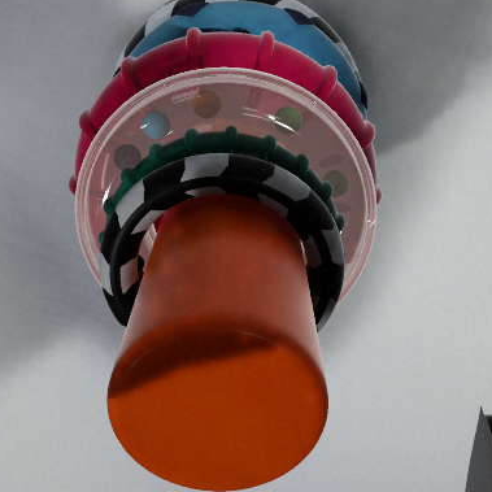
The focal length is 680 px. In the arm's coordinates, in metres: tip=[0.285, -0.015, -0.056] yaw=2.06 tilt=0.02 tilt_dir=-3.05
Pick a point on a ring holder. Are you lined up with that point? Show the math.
Ring holder: at (192, 336)
Spot straight below the gripper: (224, 394)
Error right in the image ≈ -0.005 m
Error up in the image ≈ 0.012 m
Image right, in the arm's axes = (cos(yaw), sin(yaw)) = (cos(2.06), sin(2.06)) = (-0.470, 0.883)
Image up, in the arm's axes = (-sin(yaw), cos(yaw)) = (-0.883, -0.470)
Move = error right · image right + error up · image up = -0.005 · (-0.470, 0.883) + 0.012 · (-0.883, -0.470) = (-0.008, -0.010) m
Goal = tip + move = (0.285, -0.015) + (-0.008, -0.010) = (0.277, -0.025) m
Distance to move = √((-0.008)² + (-0.010)²) = 0.013 m
Lined up (within 0.02 m)? 0.013 < 0.02, so yes
